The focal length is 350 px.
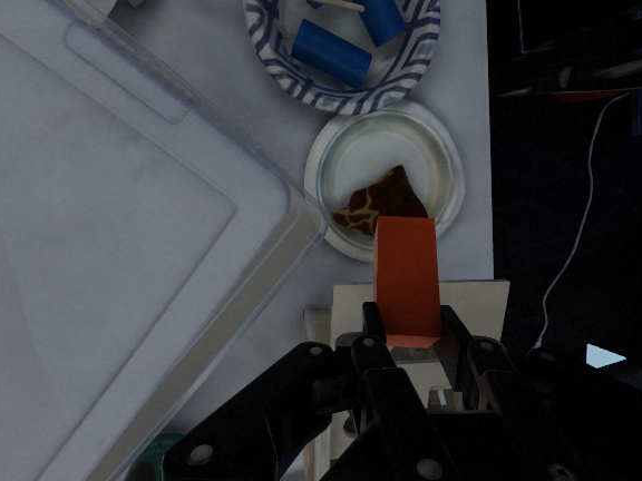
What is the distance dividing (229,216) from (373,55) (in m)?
0.207

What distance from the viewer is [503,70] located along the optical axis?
1051 millimetres

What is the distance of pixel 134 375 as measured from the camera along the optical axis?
0.719 feet

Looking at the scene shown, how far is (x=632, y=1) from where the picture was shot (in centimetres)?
28.1

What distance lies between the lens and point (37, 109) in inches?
7.28

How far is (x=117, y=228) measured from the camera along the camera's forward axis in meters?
0.201

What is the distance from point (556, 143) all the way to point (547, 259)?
41.7 centimetres

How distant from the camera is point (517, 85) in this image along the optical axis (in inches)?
42.00

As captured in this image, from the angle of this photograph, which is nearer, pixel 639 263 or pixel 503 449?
pixel 503 449

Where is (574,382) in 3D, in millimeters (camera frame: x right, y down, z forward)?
(77, 43, 101)

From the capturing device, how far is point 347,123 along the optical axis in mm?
304

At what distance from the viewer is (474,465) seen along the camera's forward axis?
74 mm

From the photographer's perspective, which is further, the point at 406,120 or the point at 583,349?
the point at 583,349

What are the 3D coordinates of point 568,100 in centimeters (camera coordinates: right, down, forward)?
(25.3, -14.3, 34.0)

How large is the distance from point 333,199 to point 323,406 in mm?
238

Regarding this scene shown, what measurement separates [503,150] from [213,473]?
4.139ft

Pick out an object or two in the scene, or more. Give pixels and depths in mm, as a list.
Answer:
- red-orange block [416,303]: 156 mm
- blue cylinder [343,61]: 279 mm

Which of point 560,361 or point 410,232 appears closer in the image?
point 560,361
